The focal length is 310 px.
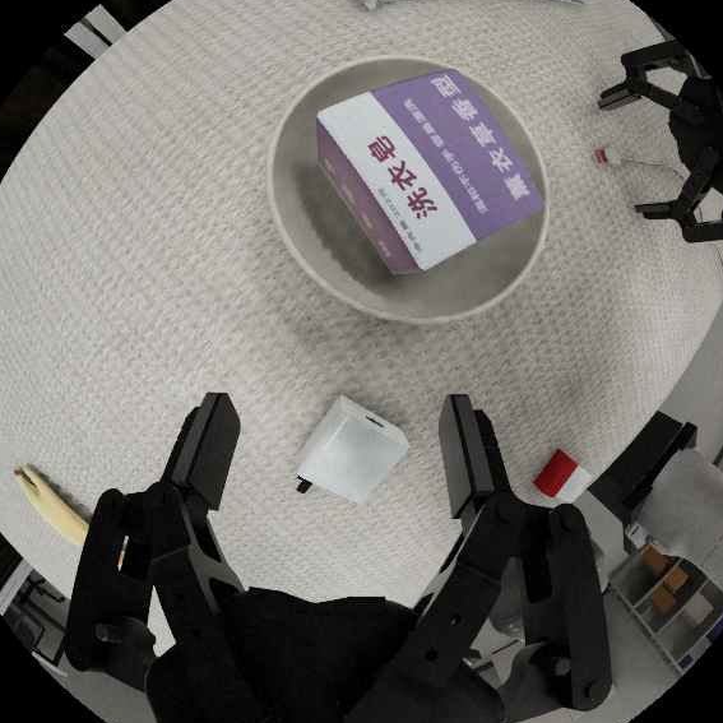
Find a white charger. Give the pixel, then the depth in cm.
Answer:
(346,440), 16.4 cm

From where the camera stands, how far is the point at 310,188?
129 mm

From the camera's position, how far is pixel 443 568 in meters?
0.071

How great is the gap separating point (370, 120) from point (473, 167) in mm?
41

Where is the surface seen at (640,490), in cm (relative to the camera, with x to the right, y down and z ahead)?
(38.0, 17.7, 26.9)

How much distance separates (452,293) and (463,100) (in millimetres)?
87

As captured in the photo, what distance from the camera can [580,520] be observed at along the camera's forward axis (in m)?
0.059

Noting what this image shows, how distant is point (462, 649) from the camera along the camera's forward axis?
0.038 m

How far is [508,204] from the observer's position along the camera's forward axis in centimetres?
9.7

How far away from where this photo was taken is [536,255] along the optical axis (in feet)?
0.370

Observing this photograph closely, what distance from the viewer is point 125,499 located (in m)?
0.066

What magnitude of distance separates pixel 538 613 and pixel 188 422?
4.85 inches

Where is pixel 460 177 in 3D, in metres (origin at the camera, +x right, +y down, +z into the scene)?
(0.036, -0.066, 0.093)

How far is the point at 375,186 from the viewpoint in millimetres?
92

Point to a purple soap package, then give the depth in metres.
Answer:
[411, 188], 0.093 metres

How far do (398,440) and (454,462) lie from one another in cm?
8.5

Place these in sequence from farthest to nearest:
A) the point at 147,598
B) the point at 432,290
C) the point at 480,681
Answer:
the point at 432,290 → the point at 147,598 → the point at 480,681

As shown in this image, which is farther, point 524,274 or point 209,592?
point 524,274

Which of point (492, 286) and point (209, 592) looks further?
point (492, 286)
